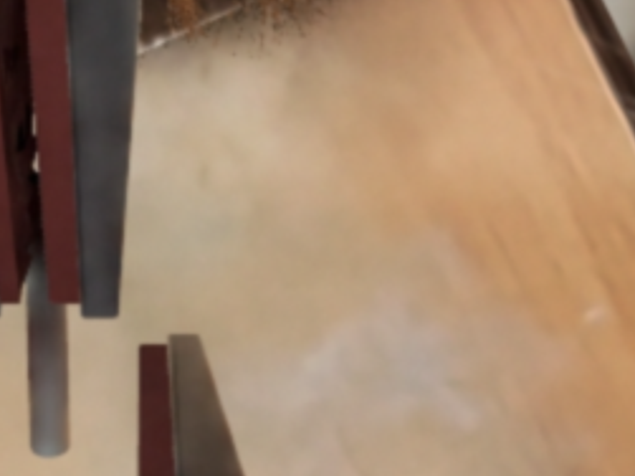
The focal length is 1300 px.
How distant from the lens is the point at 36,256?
12.6cm

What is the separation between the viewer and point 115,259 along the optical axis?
4.58 inches

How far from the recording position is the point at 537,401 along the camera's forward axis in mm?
253

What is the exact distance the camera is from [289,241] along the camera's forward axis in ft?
0.79

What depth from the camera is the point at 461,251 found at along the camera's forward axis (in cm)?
24.4

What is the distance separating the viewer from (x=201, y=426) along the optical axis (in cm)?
11.3

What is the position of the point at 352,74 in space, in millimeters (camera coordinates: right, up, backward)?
(6, 29, -233)

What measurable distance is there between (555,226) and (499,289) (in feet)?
0.05

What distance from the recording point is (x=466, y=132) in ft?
0.78

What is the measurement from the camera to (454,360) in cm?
24.9

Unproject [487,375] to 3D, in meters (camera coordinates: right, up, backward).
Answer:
(0.031, -0.025, -0.251)

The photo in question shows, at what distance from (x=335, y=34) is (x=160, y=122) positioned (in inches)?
1.37

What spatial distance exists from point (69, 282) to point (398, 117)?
126mm

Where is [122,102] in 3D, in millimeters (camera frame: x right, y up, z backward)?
(-15, 11, -102)

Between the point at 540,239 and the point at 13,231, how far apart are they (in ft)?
0.48

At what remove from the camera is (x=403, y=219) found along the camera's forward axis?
0.24 meters
